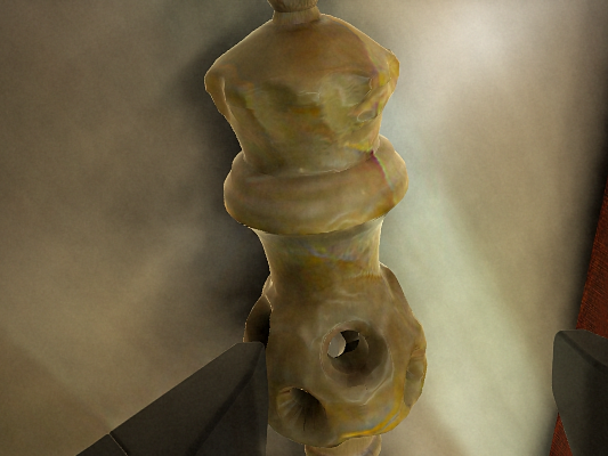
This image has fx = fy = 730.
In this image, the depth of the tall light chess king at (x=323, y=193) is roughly 9.9 centimetres.
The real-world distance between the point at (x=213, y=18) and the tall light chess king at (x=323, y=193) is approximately 3.4 centimetres.
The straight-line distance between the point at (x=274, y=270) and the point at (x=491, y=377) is 7.5 centimetres.
